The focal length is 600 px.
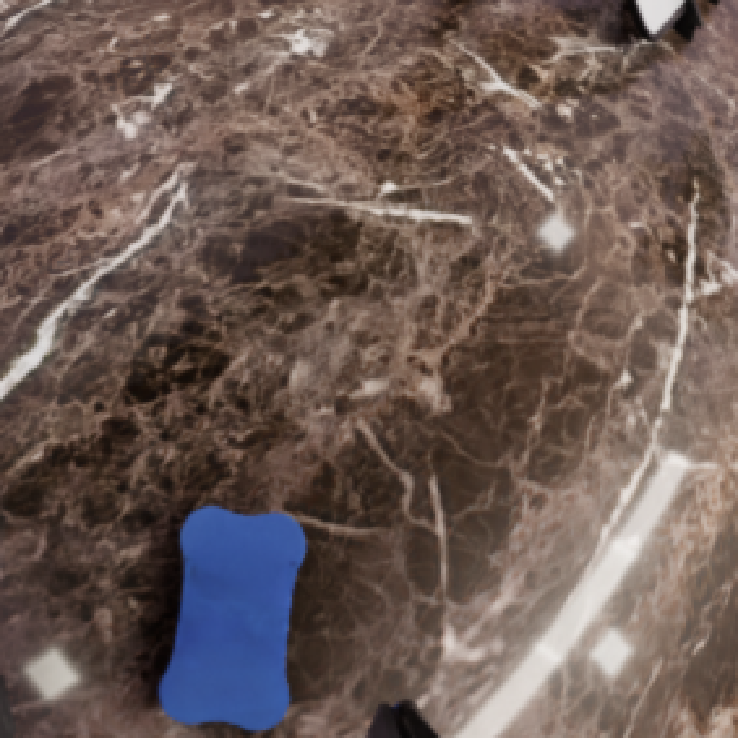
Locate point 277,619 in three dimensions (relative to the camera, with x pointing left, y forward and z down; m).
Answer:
(0.025, 0.173, 0.077)

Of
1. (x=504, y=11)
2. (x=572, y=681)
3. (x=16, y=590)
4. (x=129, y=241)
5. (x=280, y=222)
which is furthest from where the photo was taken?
(x=504, y=11)

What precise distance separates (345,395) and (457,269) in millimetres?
80

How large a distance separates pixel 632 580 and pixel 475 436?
92 mm

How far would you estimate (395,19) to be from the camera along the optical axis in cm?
33.3

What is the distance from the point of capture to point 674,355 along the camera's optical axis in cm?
27.5

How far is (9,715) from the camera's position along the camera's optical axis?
0.252 ft

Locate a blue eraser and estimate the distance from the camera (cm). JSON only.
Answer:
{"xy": [243, 645], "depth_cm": 16.7}

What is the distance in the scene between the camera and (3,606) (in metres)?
0.17

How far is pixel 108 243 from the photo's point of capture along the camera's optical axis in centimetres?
22.7

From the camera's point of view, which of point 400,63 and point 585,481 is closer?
point 585,481

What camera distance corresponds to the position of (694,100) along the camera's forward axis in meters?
0.38

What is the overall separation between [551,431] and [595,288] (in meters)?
0.08

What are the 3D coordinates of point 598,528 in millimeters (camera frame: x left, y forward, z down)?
(-96, 230, 64)

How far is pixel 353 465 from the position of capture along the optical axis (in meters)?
0.22

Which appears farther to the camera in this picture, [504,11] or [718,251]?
[504,11]

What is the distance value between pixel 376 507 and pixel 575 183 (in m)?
0.20

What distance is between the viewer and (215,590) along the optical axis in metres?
0.17
